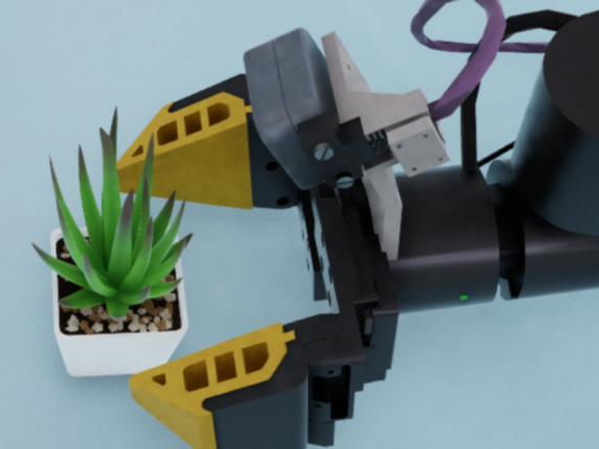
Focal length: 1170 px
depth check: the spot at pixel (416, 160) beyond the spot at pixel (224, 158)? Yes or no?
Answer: no
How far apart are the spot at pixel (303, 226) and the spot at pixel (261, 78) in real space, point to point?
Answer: roughly 4.6 inches
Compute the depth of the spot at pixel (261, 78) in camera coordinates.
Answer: roughly 15.5 inches
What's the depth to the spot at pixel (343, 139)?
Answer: roughly 14.9 inches
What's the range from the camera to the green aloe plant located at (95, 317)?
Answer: roughly 17.6 inches
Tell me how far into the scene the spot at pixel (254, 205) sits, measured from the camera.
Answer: roughly 20.2 inches
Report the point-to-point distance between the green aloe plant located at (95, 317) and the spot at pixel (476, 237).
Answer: roughly 5.9 inches
